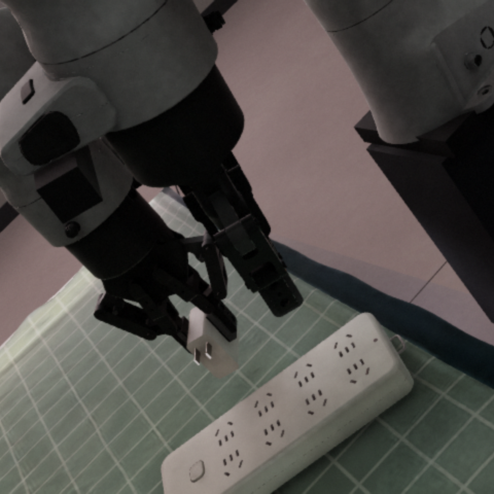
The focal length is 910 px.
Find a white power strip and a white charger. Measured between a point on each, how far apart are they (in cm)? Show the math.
White power strip: at (321, 395), depth ~ 72.4 cm
White charger: at (200, 337), depth ~ 79.5 cm
Offset across the image ~ 11.3 cm
Depth offset = 79.5 - 72.4 = 7.1 cm
Distance = sqrt(offset across the image**2 + depth offset**2) = sqrt(11.3**2 + 7.1**2) = 13.3 cm
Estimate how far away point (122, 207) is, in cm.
72.9
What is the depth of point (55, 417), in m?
1.024
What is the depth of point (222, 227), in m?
0.543
